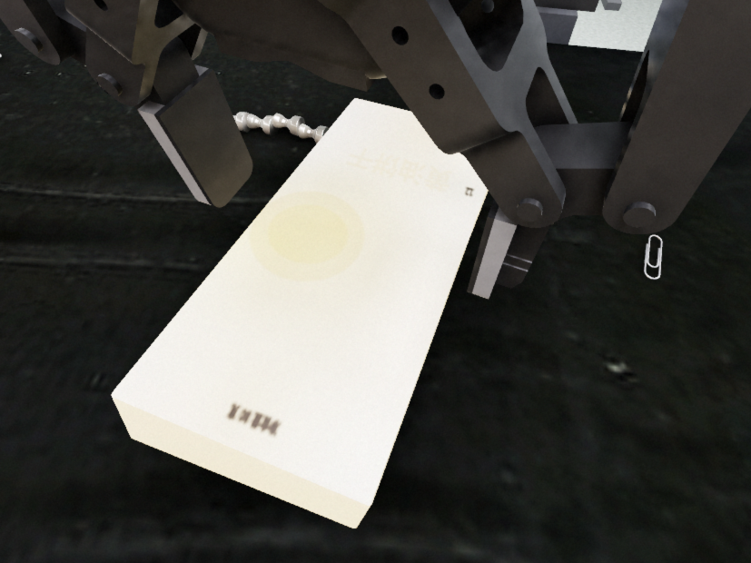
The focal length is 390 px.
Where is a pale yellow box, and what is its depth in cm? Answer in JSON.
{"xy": [315, 276], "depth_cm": 12.4}
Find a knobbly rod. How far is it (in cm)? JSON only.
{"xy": [300, 130], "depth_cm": 22.6}
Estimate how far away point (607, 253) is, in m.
0.196
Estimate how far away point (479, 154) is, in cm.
7.2
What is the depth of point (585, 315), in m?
0.177
